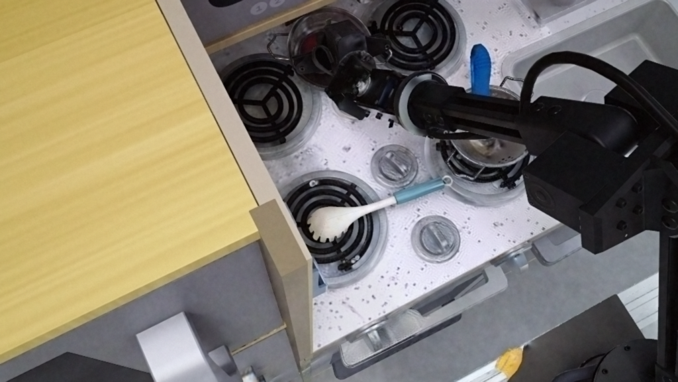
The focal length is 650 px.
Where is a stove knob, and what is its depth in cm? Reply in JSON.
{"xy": [389, 162], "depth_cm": 73.2}
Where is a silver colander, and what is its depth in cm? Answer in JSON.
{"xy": [477, 152], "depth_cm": 72.6}
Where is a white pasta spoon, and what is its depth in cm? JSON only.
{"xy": [322, 223], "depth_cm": 68.1}
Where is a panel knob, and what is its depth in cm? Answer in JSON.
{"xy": [372, 337], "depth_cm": 72.1}
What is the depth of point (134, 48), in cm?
27.6
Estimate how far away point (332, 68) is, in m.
0.659
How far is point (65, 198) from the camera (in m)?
0.253
